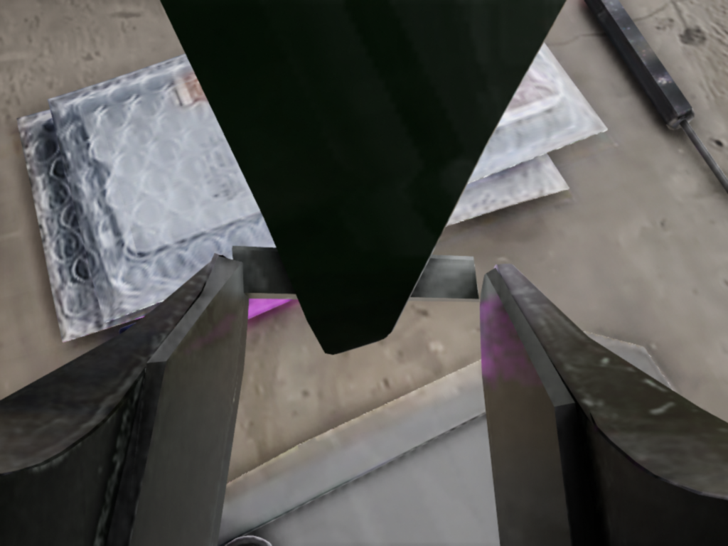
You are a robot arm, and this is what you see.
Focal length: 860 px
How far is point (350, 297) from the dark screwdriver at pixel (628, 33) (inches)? 9 inches
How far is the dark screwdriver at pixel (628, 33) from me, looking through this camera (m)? 0.34 meters
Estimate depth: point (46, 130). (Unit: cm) 30 centimeters
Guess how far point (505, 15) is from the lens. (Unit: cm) 12 centimeters
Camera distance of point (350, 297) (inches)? 6 inches
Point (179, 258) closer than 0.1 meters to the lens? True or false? false
